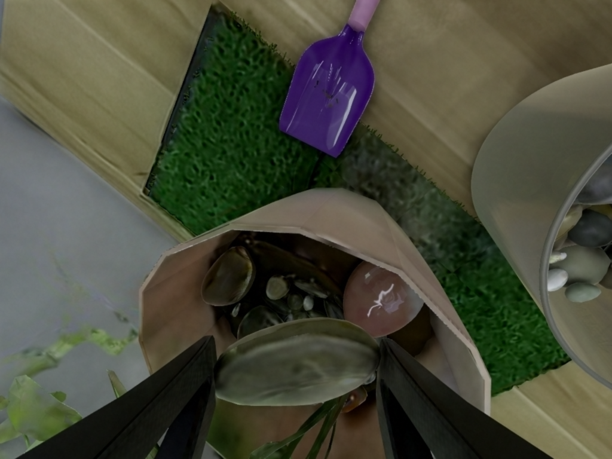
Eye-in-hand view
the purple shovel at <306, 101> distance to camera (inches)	10.0
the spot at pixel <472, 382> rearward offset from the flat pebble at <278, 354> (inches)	2.1
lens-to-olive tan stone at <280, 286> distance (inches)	8.2
